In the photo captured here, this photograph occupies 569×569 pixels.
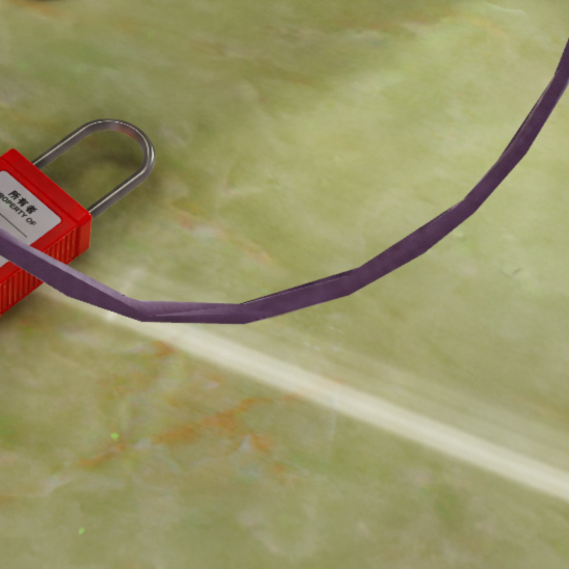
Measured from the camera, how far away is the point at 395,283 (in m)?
0.562

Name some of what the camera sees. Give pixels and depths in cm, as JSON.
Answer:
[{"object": "red padlock", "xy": [49, 225], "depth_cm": 53.0}]

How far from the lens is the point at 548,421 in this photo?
54.0cm

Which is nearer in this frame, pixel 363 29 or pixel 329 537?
pixel 329 537

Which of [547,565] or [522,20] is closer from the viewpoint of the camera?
[547,565]

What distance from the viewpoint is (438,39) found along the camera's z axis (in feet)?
2.058

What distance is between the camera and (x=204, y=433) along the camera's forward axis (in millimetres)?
519

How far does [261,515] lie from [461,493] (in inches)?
2.55

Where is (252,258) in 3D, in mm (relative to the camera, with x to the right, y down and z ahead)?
(-11, -9, 559)

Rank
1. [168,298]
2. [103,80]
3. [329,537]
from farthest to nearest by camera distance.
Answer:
[103,80] > [168,298] > [329,537]

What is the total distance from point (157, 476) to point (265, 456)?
0.035 metres

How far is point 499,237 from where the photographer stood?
22.80 inches

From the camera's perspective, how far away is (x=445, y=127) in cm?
60.4

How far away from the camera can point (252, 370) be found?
0.535 meters

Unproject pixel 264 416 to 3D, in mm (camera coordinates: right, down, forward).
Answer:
(-6, 42, 526)

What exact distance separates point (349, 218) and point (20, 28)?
5.54 inches

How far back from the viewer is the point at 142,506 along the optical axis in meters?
0.502

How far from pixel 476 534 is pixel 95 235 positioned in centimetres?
16.1
